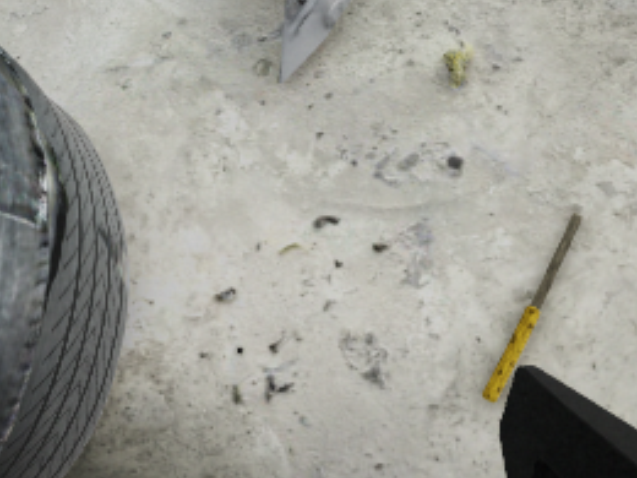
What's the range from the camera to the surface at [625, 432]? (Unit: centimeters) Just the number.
9.0
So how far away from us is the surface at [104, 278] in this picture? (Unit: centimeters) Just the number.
77.6
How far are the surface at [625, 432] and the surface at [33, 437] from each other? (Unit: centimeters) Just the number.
68.1
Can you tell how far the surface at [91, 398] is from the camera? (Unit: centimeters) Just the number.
78.2
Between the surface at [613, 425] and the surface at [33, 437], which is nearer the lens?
surface at [613, 425]
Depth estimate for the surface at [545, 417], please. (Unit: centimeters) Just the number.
10.5
